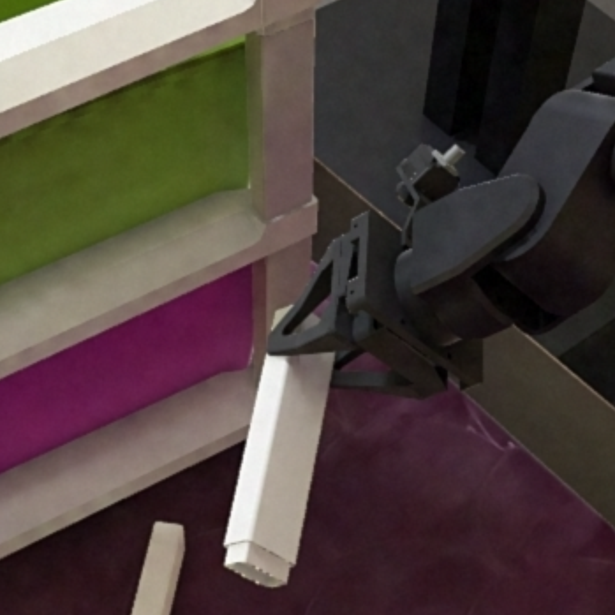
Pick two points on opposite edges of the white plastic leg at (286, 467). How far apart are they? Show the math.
Real size: about 4.0 cm
Edge pixels: (243, 458), (311, 472)
Size in the image = sqrt((311 - 243)^2 + (472 - 458)^2) = 69 px
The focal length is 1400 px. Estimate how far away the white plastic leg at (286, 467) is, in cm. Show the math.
Distance = focal length * real size / size in the image = 1400 * 4.0 / 69 = 81.2 cm
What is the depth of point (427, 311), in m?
0.746
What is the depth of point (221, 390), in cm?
105.4
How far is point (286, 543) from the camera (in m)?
0.762
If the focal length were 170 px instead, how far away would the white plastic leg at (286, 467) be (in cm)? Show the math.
Distance = focal length * real size / size in the image = 170 * 4.0 / 69 = 9.9 cm
